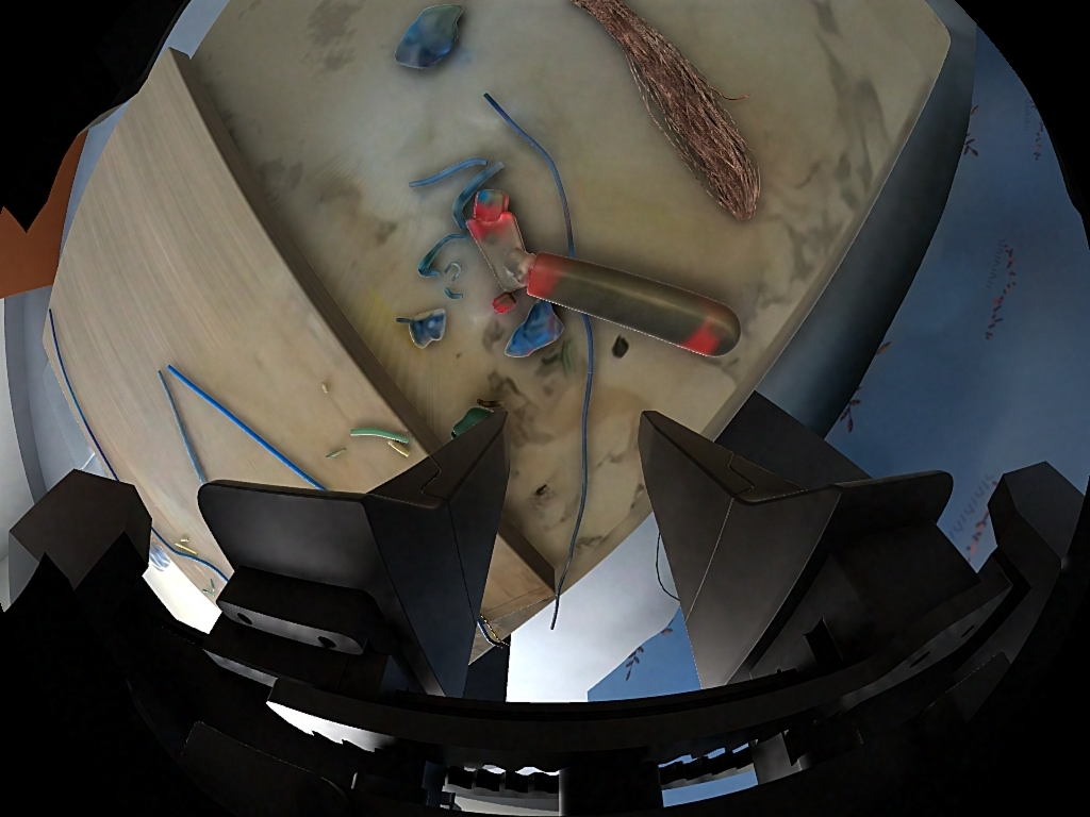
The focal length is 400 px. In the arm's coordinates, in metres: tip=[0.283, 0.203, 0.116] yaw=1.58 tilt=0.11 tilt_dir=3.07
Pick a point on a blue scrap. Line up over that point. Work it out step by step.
Blue scrap: pixel (523, 342)
Where the gripper would land: (558, 338)
Offset right in the image ≈ -0.022 m
Offset up in the image ≈ -0.001 m
Image right, in the arm's axes = (cos(yaw), sin(yaw)) = (cos(1.58), sin(1.58)) = (-0.009, 1.000)
Image up, in the arm's axes = (-sin(yaw), cos(yaw)) = (-1.000, -0.009)
Move = offset right × image right + offset up × image up = -0.022 × (-0.009, 1.000) + (-0.001) × (-1.000, -0.009) = (0.001, -0.022) m
Goal = tip + move = (0.283, 0.203) + (0.001, -0.022) = (0.284, 0.181) m
Distance to move = √(0.001² + (-0.022)²) = 0.022 m
Lined up to begin with (within 0.02 m)? 0.022 ≥ 0.02, so no
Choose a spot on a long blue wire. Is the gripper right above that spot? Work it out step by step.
Long blue wire: pixel (581, 509)
Where the gripper would land: (558, 338)
Offset right in the image ≈ 0.017 m
Offset up in the image ≈ -0.123 m
Image right, in the arm's axes = (cos(yaw), sin(yaw)) = (cos(1.58), sin(1.58)) = (-0.009, 1.000)
Image up, in the arm's axes = (-sin(yaw), cos(yaw)) = (-1.000, -0.009)
Move = offset right × image right + offset up × image up = 0.017 × (-0.009, 1.000) + (-0.123) × (-1.000, -0.009) = (0.123, 0.018) m
Goal = tip + move = (0.283, 0.203) + (0.123, 0.018) = (0.406, 0.221) m
Distance to move = √(0.123² + 0.018²) = 0.124 m
Lined up (within 0.02 m)? 0.124 ≥ 0.02, so no
